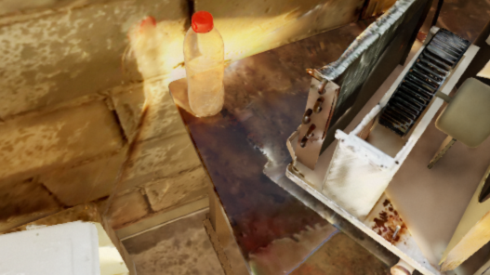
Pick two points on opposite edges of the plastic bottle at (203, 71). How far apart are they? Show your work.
Actual span ≈ 6.1 cm
Edge pixels: (186, 71), (223, 71)
Span in pixels = 223 - 186 = 37 px
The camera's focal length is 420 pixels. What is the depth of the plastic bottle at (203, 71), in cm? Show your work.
Depth = focal length · actual span / span in pixels = 420 · 6.1 / 37 = 69.2 cm
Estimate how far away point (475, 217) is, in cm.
55.1
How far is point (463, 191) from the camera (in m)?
0.68
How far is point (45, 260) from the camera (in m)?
0.57
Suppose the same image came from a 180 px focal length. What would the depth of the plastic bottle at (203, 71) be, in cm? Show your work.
Depth = focal length · actual span / span in pixels = 180 · 6.1 / 37 = 29.7 cm
